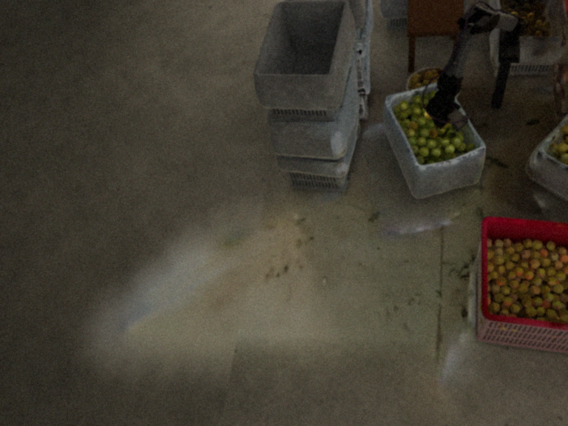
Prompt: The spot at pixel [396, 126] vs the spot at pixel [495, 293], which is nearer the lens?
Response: That's the spot at pixel [495, 293].

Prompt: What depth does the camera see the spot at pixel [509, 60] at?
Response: About 2.16 metres from the camera.

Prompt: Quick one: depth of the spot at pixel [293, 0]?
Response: That's 2.09 metres.

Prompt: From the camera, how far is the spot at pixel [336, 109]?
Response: 2.03 metres or so.

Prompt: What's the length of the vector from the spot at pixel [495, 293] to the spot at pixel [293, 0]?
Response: Straight line: 1.34 metres.

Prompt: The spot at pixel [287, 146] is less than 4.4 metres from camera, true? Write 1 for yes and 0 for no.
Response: 1

